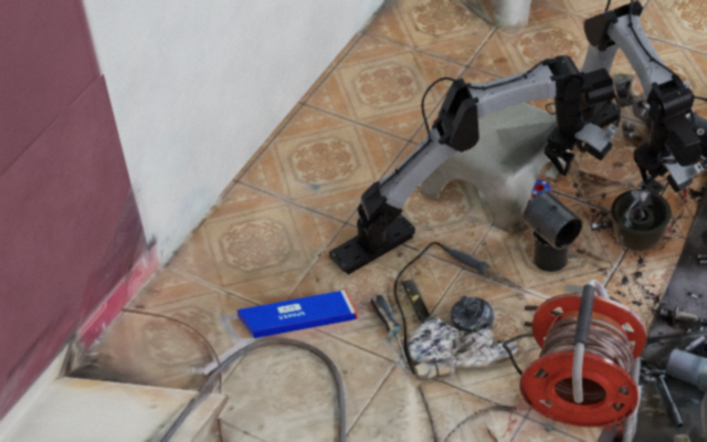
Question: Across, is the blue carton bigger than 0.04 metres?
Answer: Yep

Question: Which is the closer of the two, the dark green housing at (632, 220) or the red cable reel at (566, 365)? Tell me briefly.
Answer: the red cable reel

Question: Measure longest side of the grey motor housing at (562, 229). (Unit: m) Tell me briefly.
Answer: close to 0.13 metres

